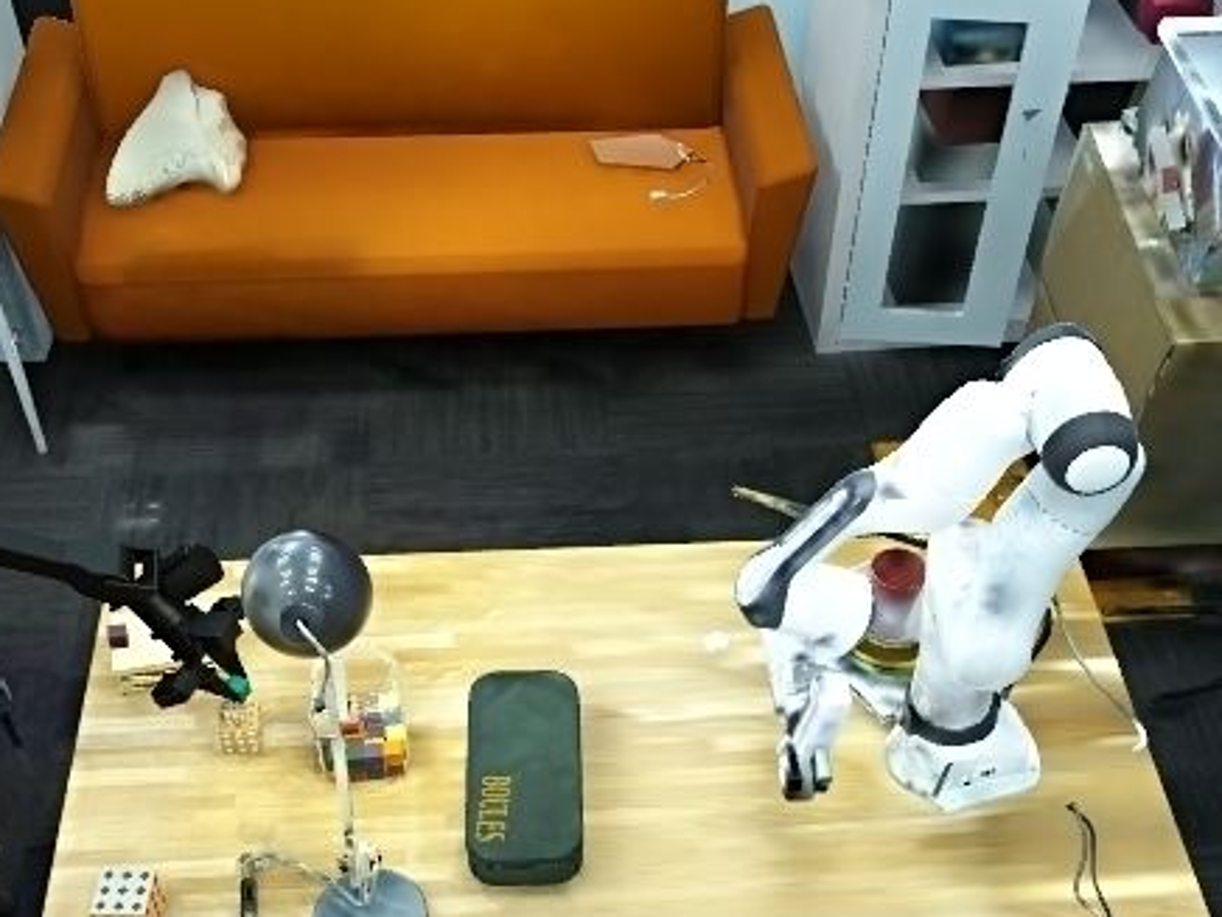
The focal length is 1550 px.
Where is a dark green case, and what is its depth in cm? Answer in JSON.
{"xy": [528, 831], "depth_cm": 206.6}
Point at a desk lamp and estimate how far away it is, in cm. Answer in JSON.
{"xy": [301, 598], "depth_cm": 174.6}
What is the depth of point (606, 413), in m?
3.82
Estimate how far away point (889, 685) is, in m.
2.32
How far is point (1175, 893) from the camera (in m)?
2.12
